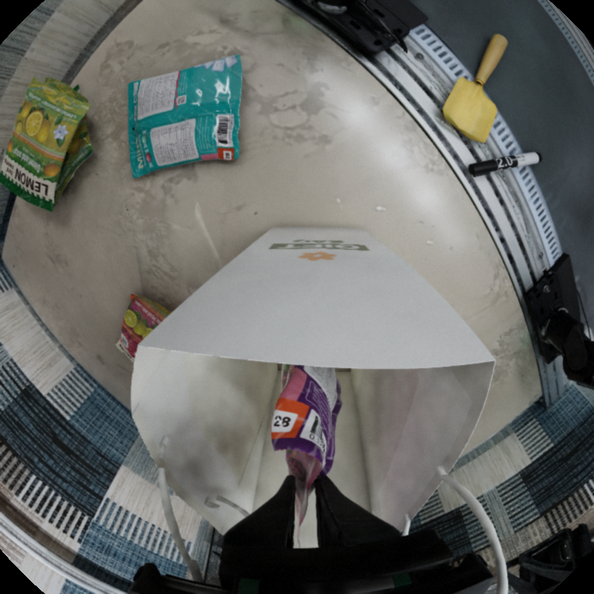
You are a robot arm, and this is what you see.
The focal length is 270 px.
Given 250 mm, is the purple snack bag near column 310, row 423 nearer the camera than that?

Yep.

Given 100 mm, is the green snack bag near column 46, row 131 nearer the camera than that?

Nope.

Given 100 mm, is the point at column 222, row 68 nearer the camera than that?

Nope.

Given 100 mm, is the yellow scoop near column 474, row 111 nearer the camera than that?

Nope.

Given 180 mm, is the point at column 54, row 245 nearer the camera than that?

Nope.

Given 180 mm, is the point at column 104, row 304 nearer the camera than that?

Nope.

